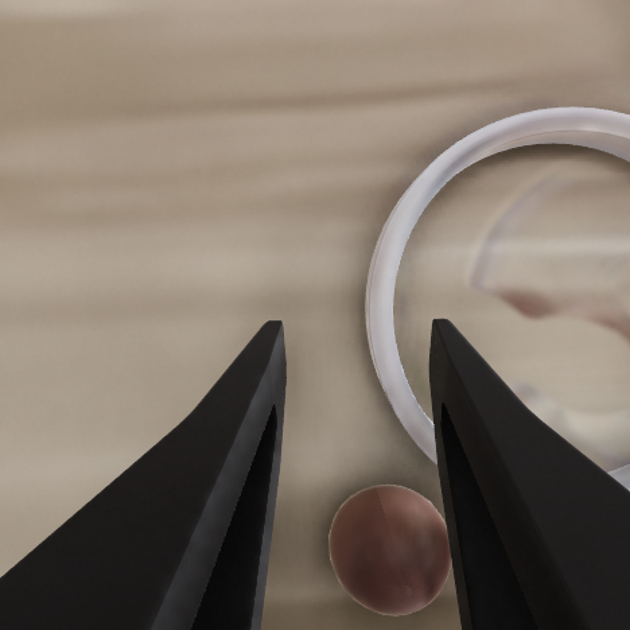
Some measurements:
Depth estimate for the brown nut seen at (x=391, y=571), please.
The brown nut seen at (x=391, y=571) sits 5.0 inches from the camera.
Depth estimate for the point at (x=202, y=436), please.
The point at (x=202, y=436) sits 3.0 inches from the camera.
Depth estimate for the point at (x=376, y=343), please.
The point at (x=376, y=343) sits 5.1 inches from the camera.
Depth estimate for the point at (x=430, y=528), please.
The point at (x=430, y=528) sits 5.2 inches from the camera.
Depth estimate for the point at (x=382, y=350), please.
The point at (x=382, y=350) sits 5.1 inches from the camera.
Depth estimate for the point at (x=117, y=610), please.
The point at (x=117, y=610) sits 2.1 inches from the camera.
